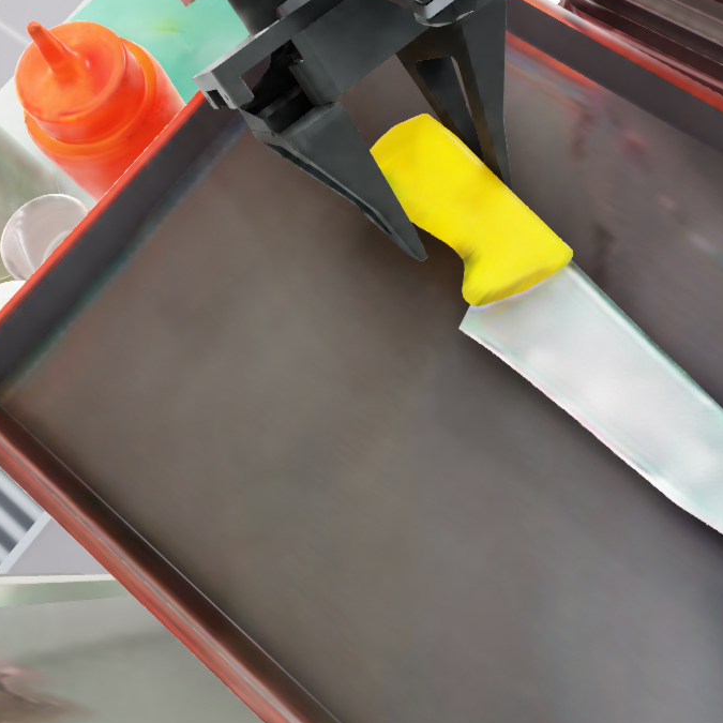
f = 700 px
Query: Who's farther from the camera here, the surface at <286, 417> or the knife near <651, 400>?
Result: surface at <286, 417>
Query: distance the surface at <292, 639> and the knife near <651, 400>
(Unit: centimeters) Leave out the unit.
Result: 16.0
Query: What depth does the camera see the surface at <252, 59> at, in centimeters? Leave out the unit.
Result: 20.7
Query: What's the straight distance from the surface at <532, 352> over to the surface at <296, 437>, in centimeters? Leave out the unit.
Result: 10.0
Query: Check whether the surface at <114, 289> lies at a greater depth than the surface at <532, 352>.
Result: Yes
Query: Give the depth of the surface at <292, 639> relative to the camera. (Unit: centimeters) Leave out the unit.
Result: 26.9
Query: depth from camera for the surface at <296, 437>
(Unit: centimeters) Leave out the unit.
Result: 28.7
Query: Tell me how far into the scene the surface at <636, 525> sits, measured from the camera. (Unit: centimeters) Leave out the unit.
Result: 26.0
